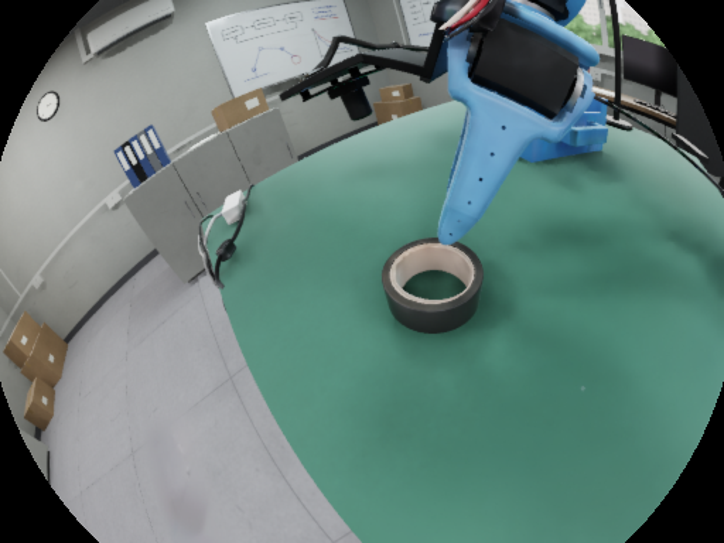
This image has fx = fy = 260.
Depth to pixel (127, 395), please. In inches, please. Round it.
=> 39 inches
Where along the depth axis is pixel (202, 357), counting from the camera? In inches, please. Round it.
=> 44 inches
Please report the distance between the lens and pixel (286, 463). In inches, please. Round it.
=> 27 inches
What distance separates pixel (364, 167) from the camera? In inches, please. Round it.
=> 12 inches
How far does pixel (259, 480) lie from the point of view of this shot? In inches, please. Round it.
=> 26 inches
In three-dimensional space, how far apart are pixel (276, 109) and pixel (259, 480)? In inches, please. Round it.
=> 80 inches
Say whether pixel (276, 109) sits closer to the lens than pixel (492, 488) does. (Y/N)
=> N
